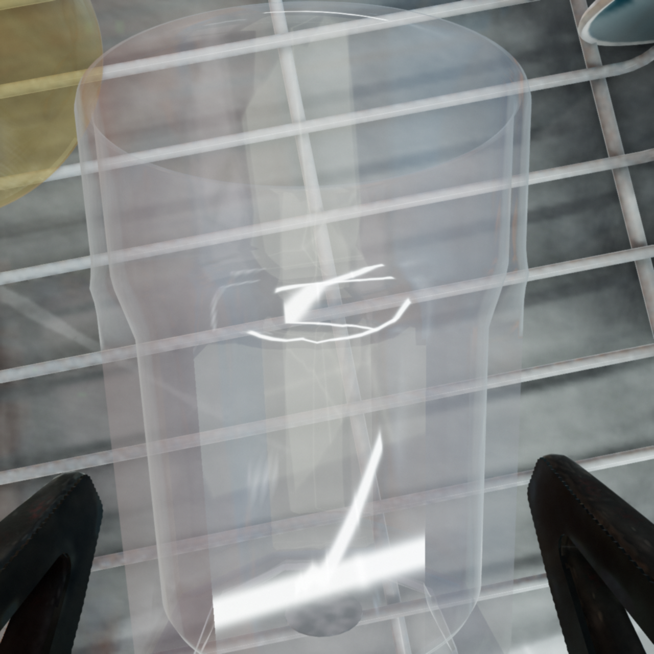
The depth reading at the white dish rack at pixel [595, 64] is 136 mm.
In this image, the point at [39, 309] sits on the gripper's left.
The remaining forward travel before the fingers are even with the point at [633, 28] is 99 mm.
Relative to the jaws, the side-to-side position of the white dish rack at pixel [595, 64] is 78 mm right.
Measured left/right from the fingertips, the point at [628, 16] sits 82 mm right.
